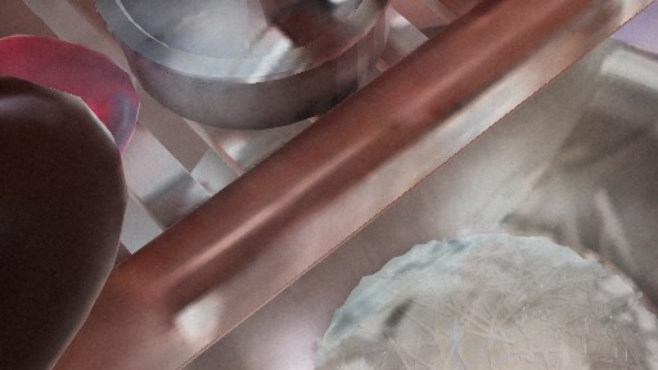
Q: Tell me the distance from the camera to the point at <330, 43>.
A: 50.4 cm
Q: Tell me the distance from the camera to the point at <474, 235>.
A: 63.8 cm
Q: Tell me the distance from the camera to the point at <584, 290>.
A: 61.3 cm
